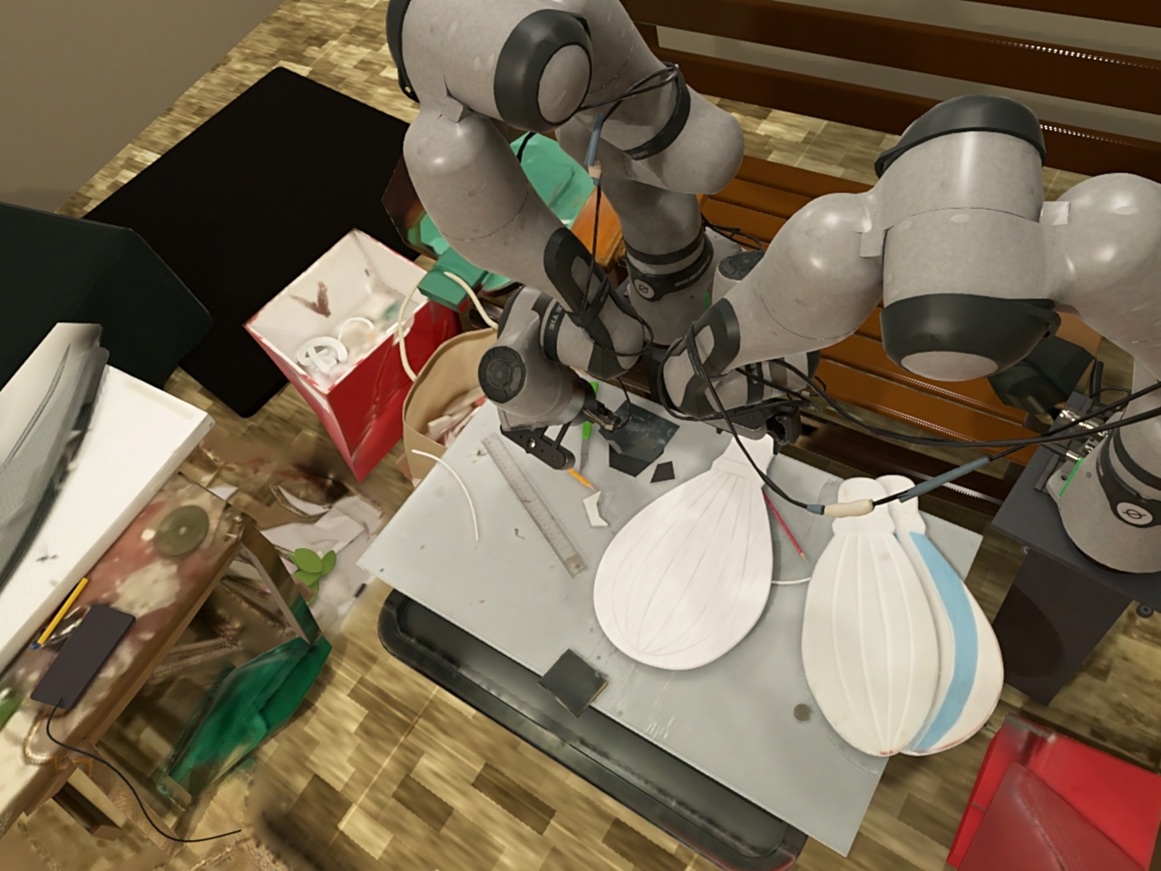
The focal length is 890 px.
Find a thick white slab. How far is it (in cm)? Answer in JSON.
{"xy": [76, 522], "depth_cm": 154.6}
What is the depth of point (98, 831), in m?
1.597
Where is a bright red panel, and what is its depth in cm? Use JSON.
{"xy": [1098, 779], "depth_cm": 138.0}
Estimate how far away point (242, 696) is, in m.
1.748
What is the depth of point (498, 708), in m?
1.270
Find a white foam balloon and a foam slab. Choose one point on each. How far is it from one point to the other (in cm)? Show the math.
White foam balloon: pixel (870, 684), depth ≈ 113.9 cm
Foam slab: pixel (36, 452), depth ≈ 161.5 cm
Offset across the image ≈ 139.2 cm
Depth offset = 161.5 - 113.9 = 47.6 cm
Straight-line distance = sqrt(offset across the image^2 + depth offset^2) = sqrt(139.2^2 + 47.6^2) = 147.1 cm
